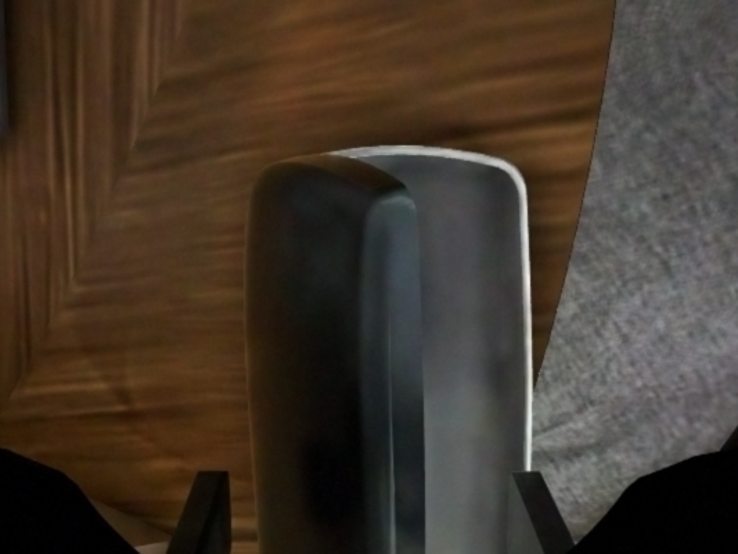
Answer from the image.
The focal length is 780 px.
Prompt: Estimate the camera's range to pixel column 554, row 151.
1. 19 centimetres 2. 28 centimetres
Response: 1. 19 centimetres

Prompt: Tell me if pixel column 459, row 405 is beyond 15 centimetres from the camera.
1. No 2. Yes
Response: 2. Yes

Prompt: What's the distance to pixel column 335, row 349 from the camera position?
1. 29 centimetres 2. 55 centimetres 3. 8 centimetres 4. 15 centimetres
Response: 4. 15 centimetres

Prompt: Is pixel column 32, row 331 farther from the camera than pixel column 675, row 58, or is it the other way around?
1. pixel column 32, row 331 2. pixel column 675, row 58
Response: 2. pixel column 675, row 58

